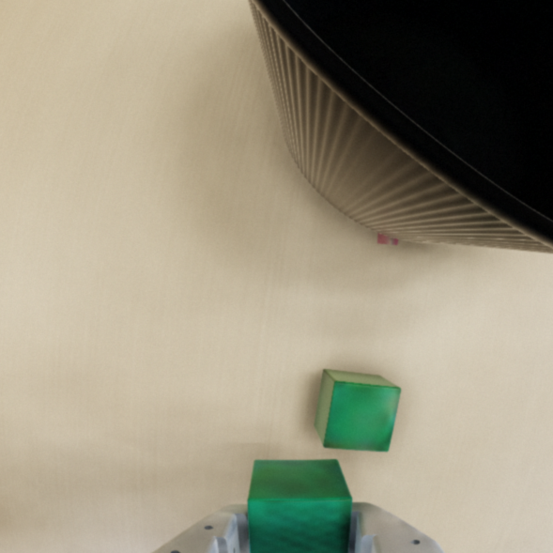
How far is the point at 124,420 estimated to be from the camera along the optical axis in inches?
4.57

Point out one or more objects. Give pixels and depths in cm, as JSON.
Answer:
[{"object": "black container", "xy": [545, 119], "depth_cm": 11.1}, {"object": "green cube", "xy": [317, 508], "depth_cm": 6.2}]

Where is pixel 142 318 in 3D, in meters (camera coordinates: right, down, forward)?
(-0.044, 0.013, 0.119)

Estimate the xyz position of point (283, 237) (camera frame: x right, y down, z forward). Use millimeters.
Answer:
(2, -13, 123)

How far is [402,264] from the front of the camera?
0.124 m

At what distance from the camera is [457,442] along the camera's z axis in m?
0.121

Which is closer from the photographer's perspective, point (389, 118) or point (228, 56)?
point (389, 118)

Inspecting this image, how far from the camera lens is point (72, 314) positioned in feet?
0.386

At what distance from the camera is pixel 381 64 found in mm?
121

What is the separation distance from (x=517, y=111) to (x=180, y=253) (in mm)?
142

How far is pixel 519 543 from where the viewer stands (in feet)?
0.390

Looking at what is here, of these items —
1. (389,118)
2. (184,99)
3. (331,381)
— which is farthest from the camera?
(184,99)

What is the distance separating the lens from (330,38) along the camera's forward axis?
0.121 meters

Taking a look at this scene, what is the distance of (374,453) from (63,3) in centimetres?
23.2

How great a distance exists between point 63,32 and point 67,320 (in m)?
0.123

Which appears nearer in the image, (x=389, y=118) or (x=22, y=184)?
(x=389, y=118)

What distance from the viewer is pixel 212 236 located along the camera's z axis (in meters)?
0.122

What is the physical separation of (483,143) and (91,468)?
18.7 centimetres
